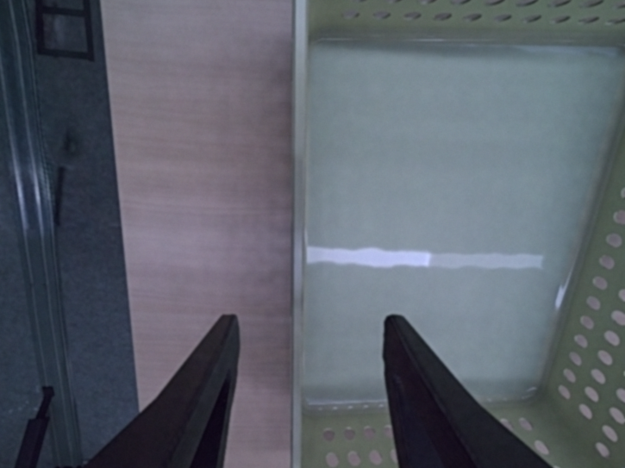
From the fingertips, the distance to the spot at (310, 424) comes to 180 mm.
Moving straight along its axis, the tool tip reaches the level of the spot at (623, 120) after 125 mm.
Seen from the wrist camera, the spot at (623, 120) is offset from the fingertips by 187 mm right.
